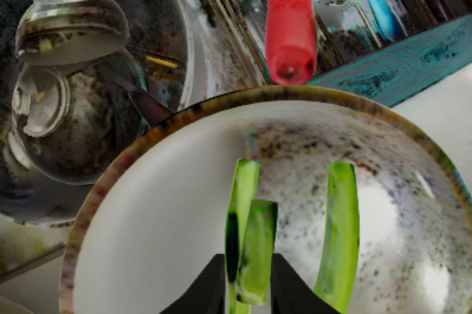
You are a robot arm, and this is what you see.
What's the depth to the teal sink rack near x=402, y=71?
A) 84 millimetres
B) 162 millimetres
C) 43 millimetres
D) 22 millimetres
B) 162 millimetres

In image terms, is the teal sink rack near x=402, y=71 left of the end effector?
A) Yes
B) No
B) No

distance camera pixel x=444, y=15
A) 67 millimetres
B) 127 millimetres
C) 463 millimetres
D) 243 millimetres
D) 243 millimetres

Tell me the gap between the fingertips and pixel x=351, y=227.
A) 47 millimetres
B) 74 millimetres
A) 47 millimetres

Looking down from my wrist, is pixel x=444, y=15 off to my left?
A) Yes
B) No
B) No

